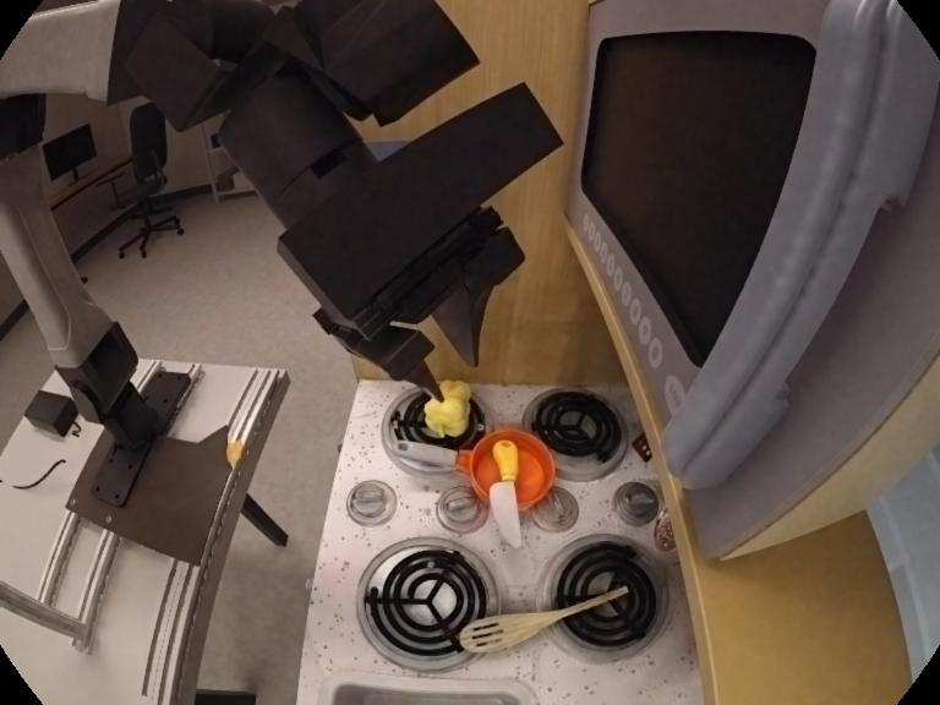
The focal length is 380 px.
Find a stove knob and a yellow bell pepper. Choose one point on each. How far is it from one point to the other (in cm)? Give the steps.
Stove knob: at (552, 502), depth ≈ 35.8 cm
Yellow bell pepper: at (455, 422), depth ≈ 39.2 cm
Gap across the image ≈ 12.5 cm
Depth gap = 39.2 - 35.8 = 3.4 cm
Straight-line distance = sqrt(gap across the image^2 + depth gap^2) = sqrt(12.5^2 + 3.4^2) = 13.0 cm
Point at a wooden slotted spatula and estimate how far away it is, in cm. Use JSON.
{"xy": [518, 633], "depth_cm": 26.0}
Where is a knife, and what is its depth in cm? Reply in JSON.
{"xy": [508, 502], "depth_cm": 34.1}
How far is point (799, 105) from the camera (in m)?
0.066
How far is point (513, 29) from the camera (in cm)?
22.5
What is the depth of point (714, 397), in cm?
8.2
